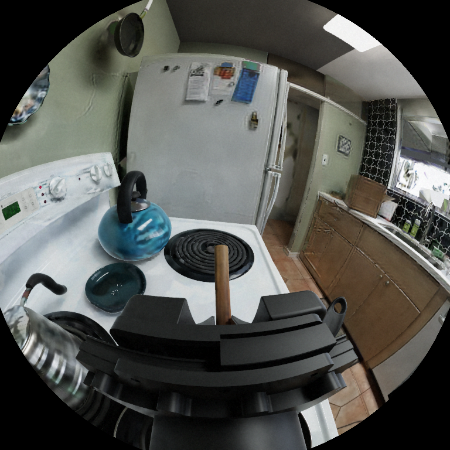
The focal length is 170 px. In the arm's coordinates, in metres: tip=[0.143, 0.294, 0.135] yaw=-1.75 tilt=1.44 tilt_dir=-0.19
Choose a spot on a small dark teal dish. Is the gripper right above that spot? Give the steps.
Small dark teal dish: at (112, 295)
Where the gripper would land: (212, 356)
Offset right in the image ≈ -0.197 m
Offset up in the image ≈ 0.082 m
Image right, in the arm's axes = (cos(yaw), sin(yaw)) = (cos(-1.75), sin(-1.75)) = (-0.178, -0.984)
Image up, in the arm's axes = (-sin(yaw), cos(yaw)) = (0.984, -0.178)
Move = offset right × image right + offset up × image up = -0.197 × (-0.178, -0.984) + 0.082 × (0.984, -0.178) = (0.116, 0.179) m
Target = tip + move = (0.143, 0.294) + (0.116, 0.179) = (0.259, 0.473) m
Length of the move = √(0.116² + 0.179²) = 0.213 m
Lined up (within 0.02 m)? 0.213 ≥ 0.02, so no
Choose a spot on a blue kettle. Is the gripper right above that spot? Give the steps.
Blue kettle: at (141, 242)
Where the gripper would land: (212, 356)
Offset right in the image ≈ -0.162 m
Offset up in the image ≈ 0.187 m
Image right, in the arm's axes = (cos(yaw), sin(yaw)) = (cos(-1.75), sin(-1.75)) = (-0.178, -0.984)
Image up, in the arm's axes = (-sin(yaw), cos(yaw)) = (0.984, -0.178)
Move = offset right × image right + offset up × image up = -0.162 × (-0.178, -0.984) + 0.187 × (0.984, -0.178) = (0.213, 0.126) m
Target = tip + move = (0.143, 0.294) + (0.213, 0.126) = (0.356, 0.420) m
Length of the move = √(0.213² + 0.126²) = 0.247 m
Lined up (within 0.02 m)? 0.247 ≥ 0.02, so no
